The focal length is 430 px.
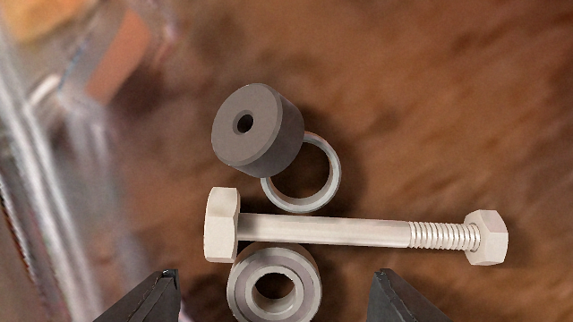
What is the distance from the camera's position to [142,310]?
7.5 cm

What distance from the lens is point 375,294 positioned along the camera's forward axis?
0.09m

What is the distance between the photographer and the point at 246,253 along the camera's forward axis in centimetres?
9.7

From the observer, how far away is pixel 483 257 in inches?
3.62

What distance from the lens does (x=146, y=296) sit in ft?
0.26

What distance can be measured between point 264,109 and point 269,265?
0.04 metres

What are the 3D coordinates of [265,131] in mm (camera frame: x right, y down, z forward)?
(-4, -5, 80)

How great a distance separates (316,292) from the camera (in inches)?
3.80

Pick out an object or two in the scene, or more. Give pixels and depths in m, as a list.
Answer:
- thick grey cylinder (268, 133): 0.079 m
- long bolt (476, 237): 0.094 m

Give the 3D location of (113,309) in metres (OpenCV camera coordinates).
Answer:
(-0.030, 0.026, 0.075)

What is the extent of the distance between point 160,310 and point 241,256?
2.3cm

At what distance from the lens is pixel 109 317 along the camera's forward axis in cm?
7.2

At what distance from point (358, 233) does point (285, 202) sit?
1.7 cm

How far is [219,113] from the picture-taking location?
8.9cm
